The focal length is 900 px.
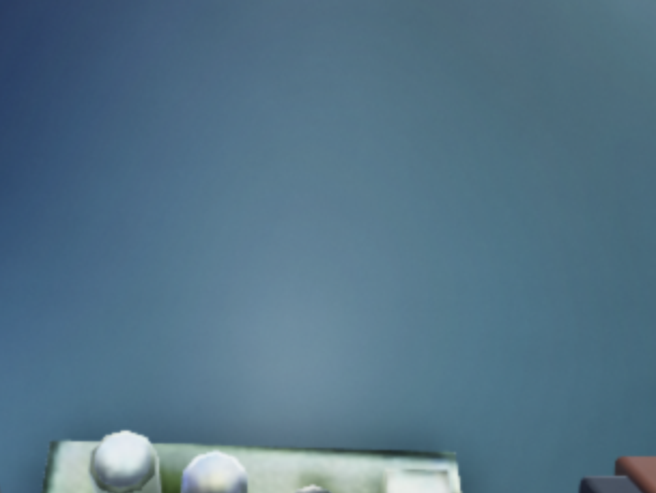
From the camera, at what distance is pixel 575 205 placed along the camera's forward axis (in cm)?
20.5

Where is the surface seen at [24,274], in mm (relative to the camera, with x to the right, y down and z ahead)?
(-62, 6, 179)

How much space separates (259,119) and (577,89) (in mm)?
80

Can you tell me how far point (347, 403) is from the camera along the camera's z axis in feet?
0.55

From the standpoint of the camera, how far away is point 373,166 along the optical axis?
20.7 cm

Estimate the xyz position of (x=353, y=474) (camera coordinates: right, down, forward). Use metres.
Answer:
(0.004, 0.039, 0.155)

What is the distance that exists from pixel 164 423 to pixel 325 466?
0.099 feet

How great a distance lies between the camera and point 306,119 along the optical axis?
0.705 feet

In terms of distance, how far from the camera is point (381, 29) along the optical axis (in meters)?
0.24

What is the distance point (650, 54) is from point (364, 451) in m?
0.14

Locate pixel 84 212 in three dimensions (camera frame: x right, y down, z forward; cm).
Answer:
(-5.2, -0.7, 19.1)

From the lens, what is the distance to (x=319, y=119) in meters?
0.21

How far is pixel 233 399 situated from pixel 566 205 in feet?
0.29

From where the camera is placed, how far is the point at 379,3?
9.68 inches

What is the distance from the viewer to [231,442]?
6.34 inches

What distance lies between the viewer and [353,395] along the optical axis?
17.0cm
